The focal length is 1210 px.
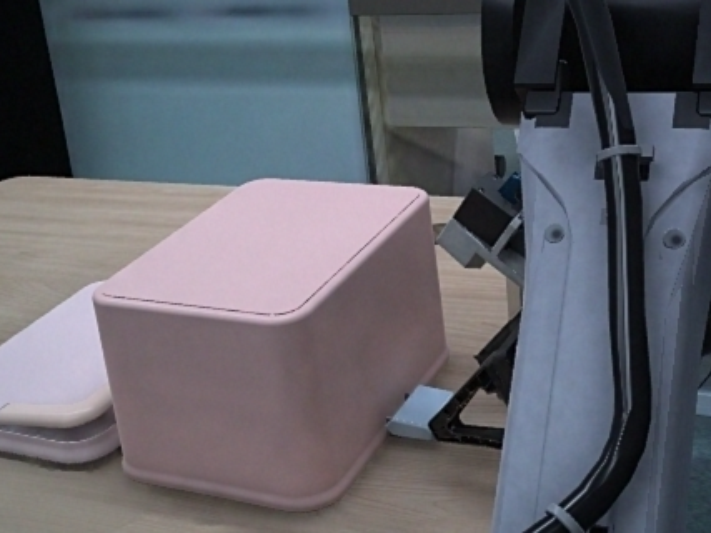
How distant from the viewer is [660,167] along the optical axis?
0.333 meters

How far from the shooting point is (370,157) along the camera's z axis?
7.460 ft

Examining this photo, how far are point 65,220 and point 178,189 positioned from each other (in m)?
0.122

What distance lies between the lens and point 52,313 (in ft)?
3.065

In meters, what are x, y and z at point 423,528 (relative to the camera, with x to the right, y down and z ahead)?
(0.039, 0.148, 0.681)

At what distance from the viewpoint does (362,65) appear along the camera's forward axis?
7.219 feet

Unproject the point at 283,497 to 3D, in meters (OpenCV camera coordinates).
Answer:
(-0.042, 0.135, 0.707)

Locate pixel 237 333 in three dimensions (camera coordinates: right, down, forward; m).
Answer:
(-0.066, 0.038, 0.674)

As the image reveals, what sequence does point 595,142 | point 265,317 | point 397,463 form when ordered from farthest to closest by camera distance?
point 397,463, point 265,317, point 595,142

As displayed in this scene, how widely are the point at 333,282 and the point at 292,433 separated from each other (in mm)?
90

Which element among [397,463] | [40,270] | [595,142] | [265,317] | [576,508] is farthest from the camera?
[40,270]

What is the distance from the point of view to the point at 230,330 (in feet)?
2.214

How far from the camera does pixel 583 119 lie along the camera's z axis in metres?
0.346

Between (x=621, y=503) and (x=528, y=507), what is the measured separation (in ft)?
0.080

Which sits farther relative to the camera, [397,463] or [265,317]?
[397,463]

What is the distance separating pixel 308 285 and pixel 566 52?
0.355 meters

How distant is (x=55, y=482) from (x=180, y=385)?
127mm

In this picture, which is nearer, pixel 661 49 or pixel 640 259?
pixel 640 259

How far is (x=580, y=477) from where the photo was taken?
314 millimetres

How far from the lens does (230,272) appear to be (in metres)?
0.724

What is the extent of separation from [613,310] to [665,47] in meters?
0.085

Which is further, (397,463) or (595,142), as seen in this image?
(397,463)

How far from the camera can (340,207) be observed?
2.631 feet
